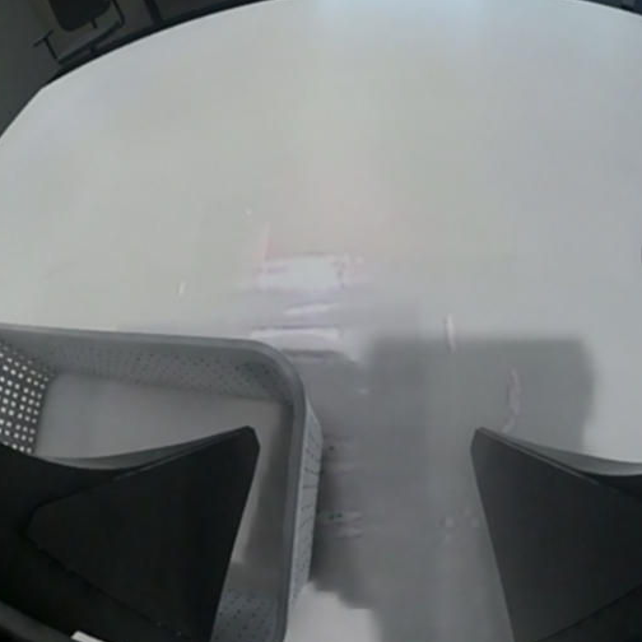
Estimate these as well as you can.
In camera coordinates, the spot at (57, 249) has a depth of 257 millimeters.
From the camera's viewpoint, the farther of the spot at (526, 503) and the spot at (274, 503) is the spot at (274, 503).
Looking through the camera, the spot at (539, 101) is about 231 millimeters away.
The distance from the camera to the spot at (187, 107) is 308 millimeters.
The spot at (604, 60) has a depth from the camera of 258 millimeters.
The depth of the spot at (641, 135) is 201 millimeters.
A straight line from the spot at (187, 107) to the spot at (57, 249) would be 169 millimeters long.
